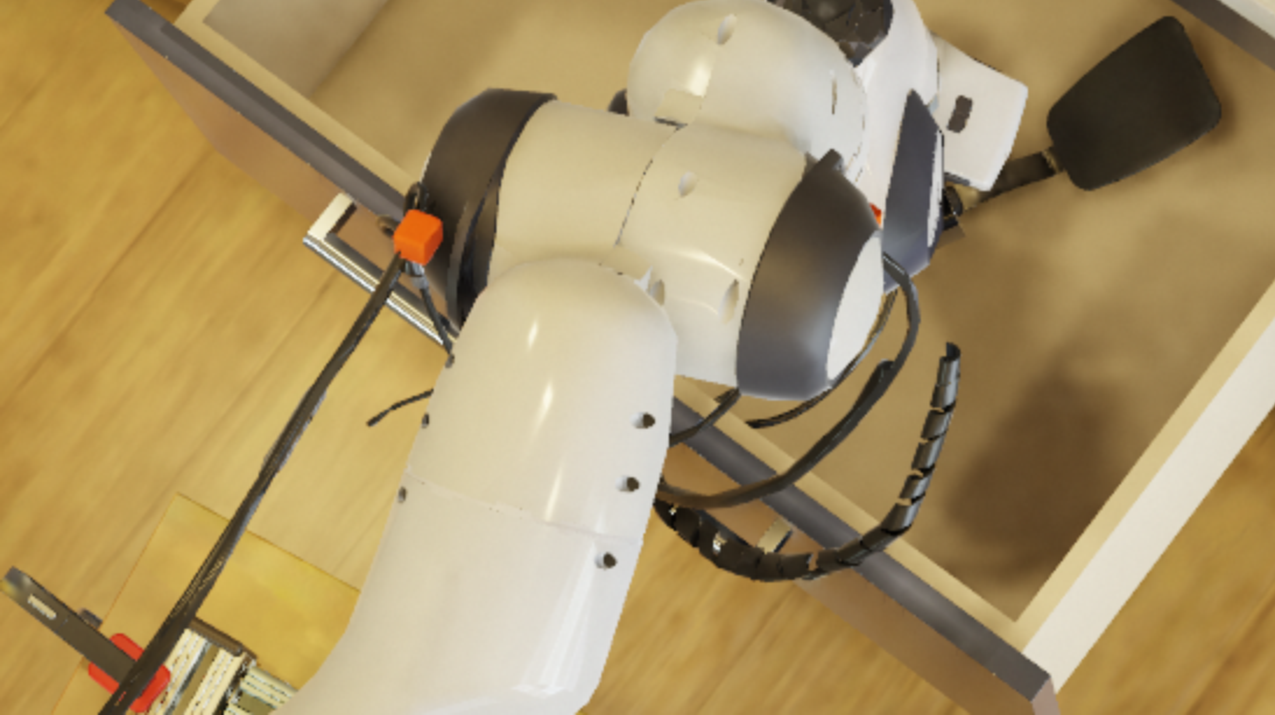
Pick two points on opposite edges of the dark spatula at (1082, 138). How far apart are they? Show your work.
Real size ≈ 6.6 cm
Endpoints: (1056, 100), (1112, 183)
Size in the image = √((1112 - 1056)² + (183 - 100)²) = 100 px
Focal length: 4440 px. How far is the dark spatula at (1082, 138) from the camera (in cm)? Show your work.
Depth = focal length × real size / size in the image = 4440 × 6.6 / 100 = 293.0 cm
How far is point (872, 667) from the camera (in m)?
3.14
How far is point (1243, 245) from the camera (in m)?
2.75
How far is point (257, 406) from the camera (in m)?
3.24
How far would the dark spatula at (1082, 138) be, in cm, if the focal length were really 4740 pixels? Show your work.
Depth = focal length × real size / size in the image = 4740 × 6.6 / 100 = 312.8 cm
